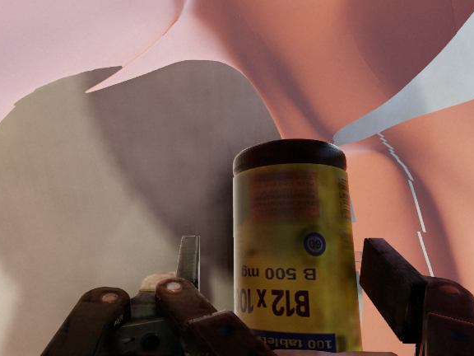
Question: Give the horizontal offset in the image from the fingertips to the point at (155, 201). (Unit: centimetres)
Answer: Left 5.4 cm.

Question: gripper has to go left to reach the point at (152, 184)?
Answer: Yes.

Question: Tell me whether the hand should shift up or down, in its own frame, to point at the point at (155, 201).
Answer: Up.

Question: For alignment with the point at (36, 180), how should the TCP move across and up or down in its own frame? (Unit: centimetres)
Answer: Left 10.6 cm, up 2.7 cm.

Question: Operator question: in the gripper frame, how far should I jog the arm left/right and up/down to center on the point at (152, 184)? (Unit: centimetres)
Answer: Left 5.5 cm, up 2.3 cm.

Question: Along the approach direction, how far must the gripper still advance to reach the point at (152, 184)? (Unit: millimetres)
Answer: 24 mm.

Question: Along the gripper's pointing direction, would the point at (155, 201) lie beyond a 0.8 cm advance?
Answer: Yes.

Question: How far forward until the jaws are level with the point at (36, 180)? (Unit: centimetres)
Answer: 1.3 cm.

